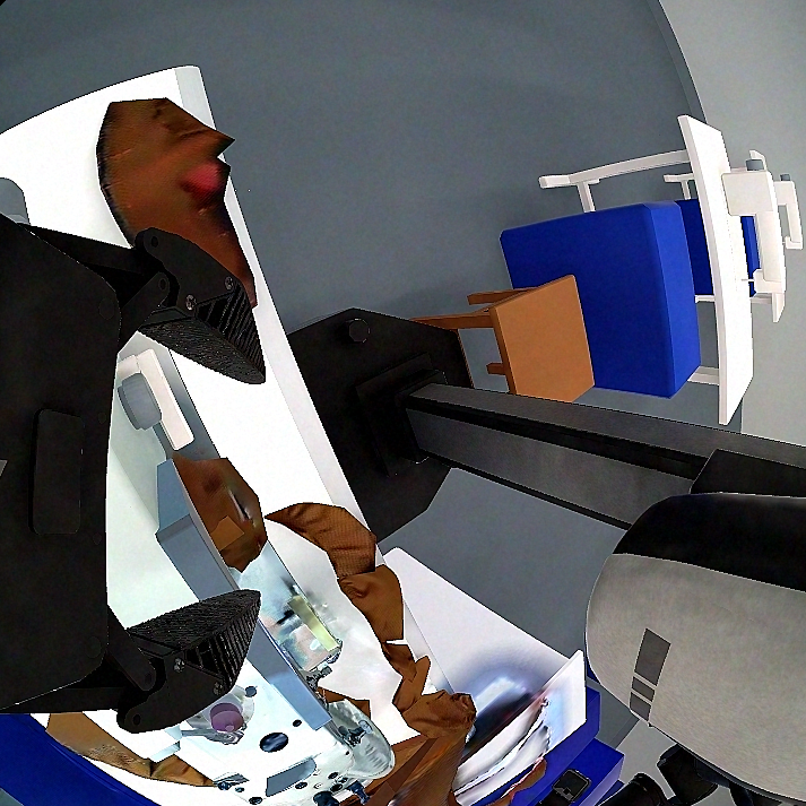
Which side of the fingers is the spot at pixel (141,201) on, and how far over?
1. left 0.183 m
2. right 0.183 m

1

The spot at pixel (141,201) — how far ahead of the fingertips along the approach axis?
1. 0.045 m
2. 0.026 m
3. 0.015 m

2

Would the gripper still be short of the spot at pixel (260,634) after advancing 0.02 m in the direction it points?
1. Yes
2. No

1

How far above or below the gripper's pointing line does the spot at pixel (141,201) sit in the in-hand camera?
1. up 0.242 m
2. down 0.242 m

1

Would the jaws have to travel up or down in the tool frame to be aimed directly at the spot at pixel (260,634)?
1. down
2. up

1

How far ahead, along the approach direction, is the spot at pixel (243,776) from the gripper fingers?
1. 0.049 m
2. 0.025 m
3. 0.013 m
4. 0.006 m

1

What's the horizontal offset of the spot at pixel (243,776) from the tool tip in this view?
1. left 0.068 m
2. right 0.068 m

1

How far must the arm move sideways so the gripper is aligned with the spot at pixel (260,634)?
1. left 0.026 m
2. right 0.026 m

1

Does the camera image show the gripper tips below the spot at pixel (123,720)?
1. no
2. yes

1

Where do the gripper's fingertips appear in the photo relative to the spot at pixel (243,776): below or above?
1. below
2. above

2

